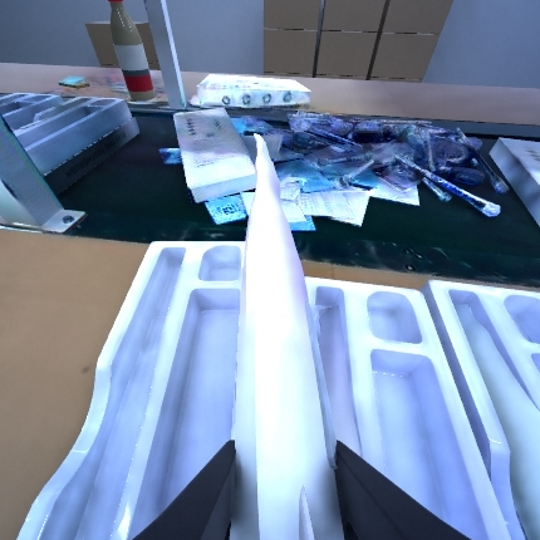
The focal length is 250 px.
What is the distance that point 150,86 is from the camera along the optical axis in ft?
2.075

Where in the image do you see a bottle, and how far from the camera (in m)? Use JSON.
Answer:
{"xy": [128, 39], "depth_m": 0.549}

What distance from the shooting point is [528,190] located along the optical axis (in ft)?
1.226

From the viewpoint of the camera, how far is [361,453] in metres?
0.140

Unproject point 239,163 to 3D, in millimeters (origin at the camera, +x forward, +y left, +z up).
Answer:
(383, 49, 170)

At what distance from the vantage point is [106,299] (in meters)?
0.237

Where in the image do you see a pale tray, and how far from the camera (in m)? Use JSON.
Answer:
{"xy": [54, 135], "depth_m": 0.350}

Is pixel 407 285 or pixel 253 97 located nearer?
pixel 407 285

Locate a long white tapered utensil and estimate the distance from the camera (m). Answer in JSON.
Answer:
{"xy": [293, 526], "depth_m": 0.046}

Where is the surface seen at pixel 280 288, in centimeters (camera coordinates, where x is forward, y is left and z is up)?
(7.8, -0.3, -0.5)

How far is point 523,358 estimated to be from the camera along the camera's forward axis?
173 mm

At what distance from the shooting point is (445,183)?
0.382 m

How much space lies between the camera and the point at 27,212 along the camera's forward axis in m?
0.280

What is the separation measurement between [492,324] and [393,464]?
12.3 centimetres

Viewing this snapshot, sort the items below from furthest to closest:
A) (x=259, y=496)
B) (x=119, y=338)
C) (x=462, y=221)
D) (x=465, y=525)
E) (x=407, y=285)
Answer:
1. (x=462, y=221)
2. (x=407, y=285)
3. (x=119, y=338)
4. (x=465, y=525)
5. (x=259, y=496)

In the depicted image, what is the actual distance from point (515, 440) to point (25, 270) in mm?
421

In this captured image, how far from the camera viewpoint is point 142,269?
216 millimetres

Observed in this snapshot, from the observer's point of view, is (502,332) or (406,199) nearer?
(502,332)

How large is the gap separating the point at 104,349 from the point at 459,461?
0.218 metres

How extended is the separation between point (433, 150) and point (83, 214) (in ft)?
1.890
